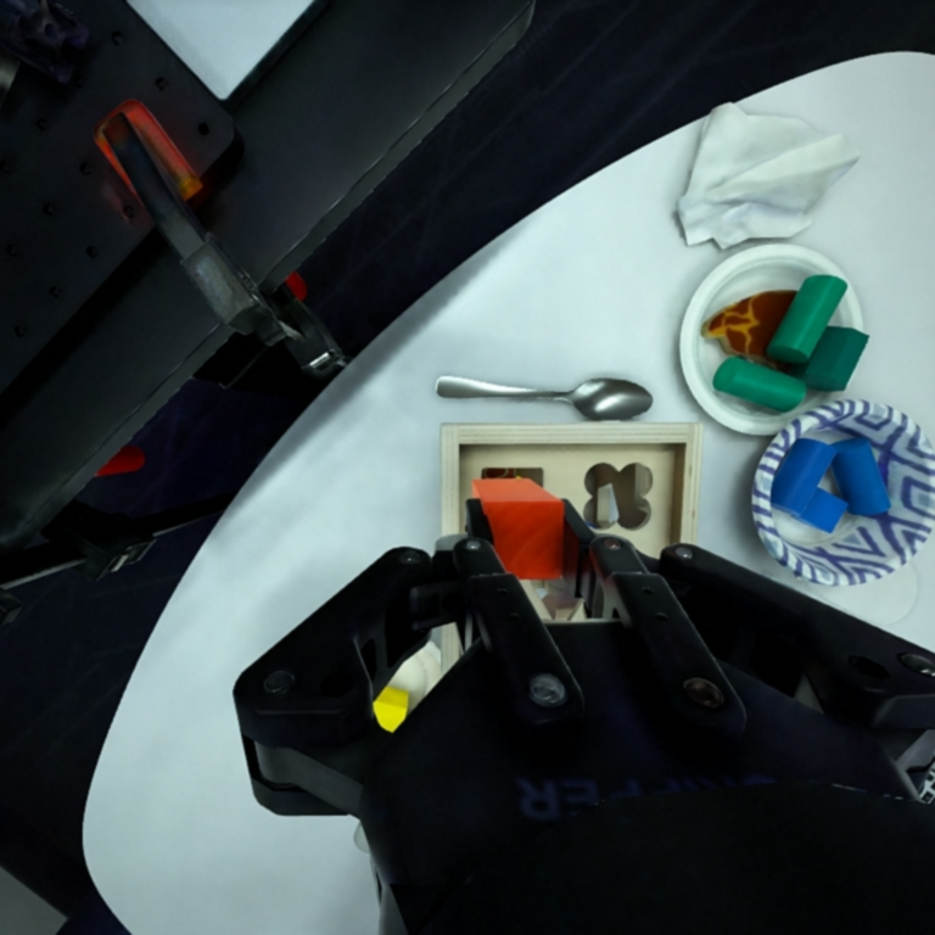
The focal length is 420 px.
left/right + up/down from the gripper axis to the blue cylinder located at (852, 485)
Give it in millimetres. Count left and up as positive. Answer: [-313, -50]
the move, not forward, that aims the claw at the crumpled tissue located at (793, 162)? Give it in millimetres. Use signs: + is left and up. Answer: [-226, 187]
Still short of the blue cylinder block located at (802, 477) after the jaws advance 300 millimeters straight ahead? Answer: Nope
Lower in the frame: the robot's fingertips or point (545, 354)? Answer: The robot's fingertips
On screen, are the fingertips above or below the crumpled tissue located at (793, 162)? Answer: Below
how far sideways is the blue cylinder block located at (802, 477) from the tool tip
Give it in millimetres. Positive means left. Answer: -265
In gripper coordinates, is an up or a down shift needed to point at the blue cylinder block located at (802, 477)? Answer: down
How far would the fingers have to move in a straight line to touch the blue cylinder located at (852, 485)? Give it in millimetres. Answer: 356
